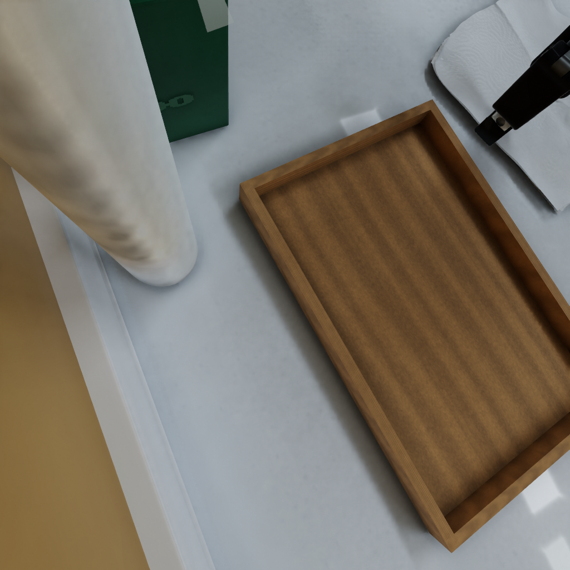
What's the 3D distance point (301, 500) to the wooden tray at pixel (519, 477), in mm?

155 millimeters

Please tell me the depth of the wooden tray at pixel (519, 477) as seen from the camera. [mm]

235 millimeters

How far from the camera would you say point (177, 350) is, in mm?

240 millimeters

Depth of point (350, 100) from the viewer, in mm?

308 millimeters

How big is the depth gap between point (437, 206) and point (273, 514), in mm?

61 millimeters

